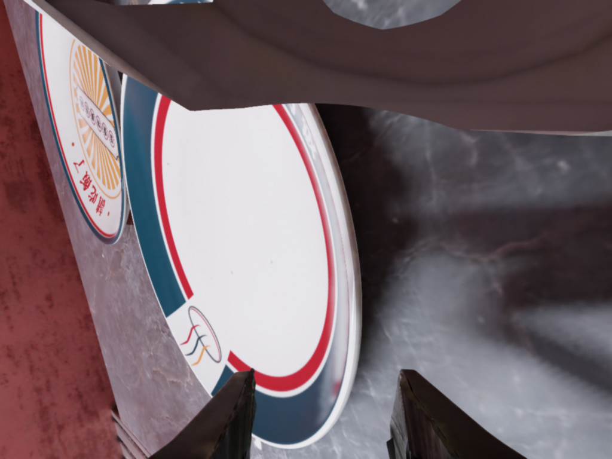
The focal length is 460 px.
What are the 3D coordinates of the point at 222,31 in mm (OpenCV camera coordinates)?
(-3, -8, 18)

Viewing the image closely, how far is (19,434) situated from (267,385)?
53.5 cm

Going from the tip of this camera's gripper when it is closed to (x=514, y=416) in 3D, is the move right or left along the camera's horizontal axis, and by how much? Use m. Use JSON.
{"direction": "right", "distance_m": 0.047}

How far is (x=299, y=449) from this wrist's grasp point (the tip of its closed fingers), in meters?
0.122

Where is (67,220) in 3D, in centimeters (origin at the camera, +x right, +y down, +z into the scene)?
(-28.4, -1.0, 54.3)

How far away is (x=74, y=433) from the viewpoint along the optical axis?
0.601m

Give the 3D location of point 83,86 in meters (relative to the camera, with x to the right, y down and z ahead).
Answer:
(-0.159, -0.102, 0.326)

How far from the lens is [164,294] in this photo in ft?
0.834

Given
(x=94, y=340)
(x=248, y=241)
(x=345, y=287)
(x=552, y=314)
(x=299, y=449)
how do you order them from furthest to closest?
(x=94, y=340), (x=299, y=449), (x=248, y=241), (x=345, y=287), (x=552, y=314)

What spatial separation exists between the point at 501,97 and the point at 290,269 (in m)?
0.150

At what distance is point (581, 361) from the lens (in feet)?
0.313

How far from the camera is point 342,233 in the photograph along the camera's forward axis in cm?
11.5

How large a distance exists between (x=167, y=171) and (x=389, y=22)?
15.3cm

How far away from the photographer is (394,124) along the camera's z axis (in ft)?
0.392

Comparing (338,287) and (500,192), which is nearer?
(500,192)

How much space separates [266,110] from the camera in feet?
0.498

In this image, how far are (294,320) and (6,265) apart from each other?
1.762 ft

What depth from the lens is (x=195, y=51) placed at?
18mm

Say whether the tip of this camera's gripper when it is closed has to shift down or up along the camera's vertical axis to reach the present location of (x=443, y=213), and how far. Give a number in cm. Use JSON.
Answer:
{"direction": "up", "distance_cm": 4.2}

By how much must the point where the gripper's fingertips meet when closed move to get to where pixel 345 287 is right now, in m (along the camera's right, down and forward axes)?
(0.007, -0.022, 0.025)

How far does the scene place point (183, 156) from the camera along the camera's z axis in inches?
8.54

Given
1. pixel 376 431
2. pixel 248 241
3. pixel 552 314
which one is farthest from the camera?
pixel 248 241

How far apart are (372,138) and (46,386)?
0.619 m

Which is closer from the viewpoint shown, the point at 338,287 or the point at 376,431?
the point at 338,287

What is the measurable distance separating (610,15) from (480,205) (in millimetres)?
93

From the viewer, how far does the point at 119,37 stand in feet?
0.057
